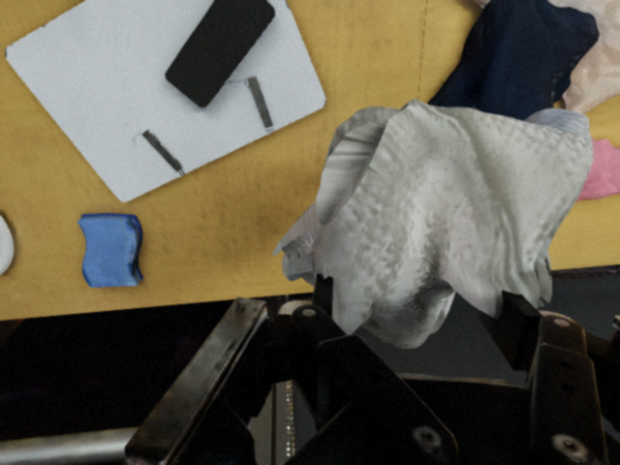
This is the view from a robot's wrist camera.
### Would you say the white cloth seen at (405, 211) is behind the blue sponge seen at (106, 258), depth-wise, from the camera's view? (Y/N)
N.

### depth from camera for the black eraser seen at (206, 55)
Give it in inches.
Approximately 15.0 inches.

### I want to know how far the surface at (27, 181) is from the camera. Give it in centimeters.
Approximately 46.5 centimeters.

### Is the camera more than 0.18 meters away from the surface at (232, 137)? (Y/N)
Y.

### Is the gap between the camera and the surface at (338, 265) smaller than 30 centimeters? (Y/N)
Y.

